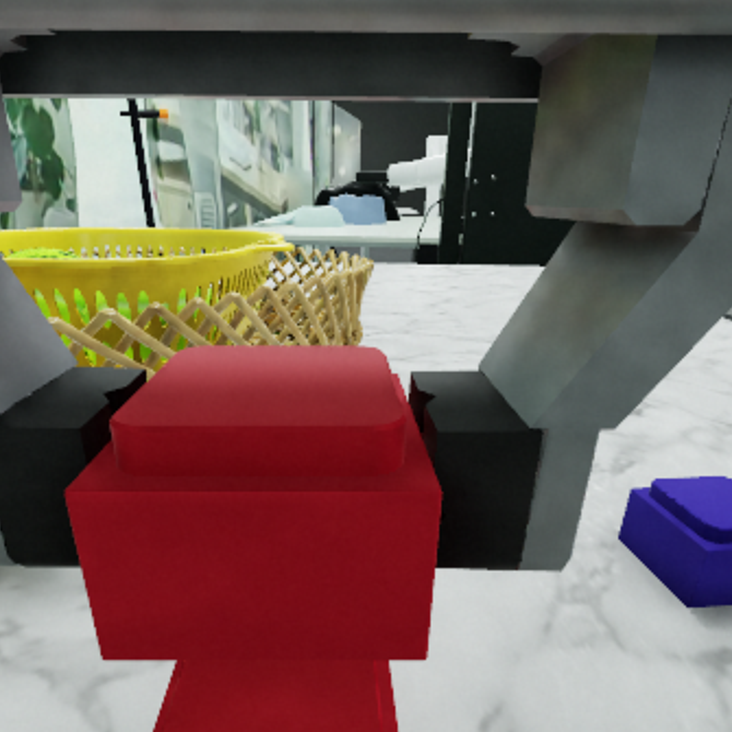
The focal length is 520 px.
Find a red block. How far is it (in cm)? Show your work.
Location: (239, 446)
Edges: (65, 502), (440, 502)
Size in pixels = 440 - 65 = 375 px
Actual size: about 3.1 cm
Distance from the camera = focal length * actual size / size in pixels = 520 * 3.1 / 375 = 4.3 cm
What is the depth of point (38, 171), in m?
0.83
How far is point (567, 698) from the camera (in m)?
0.12
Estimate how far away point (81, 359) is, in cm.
18.4
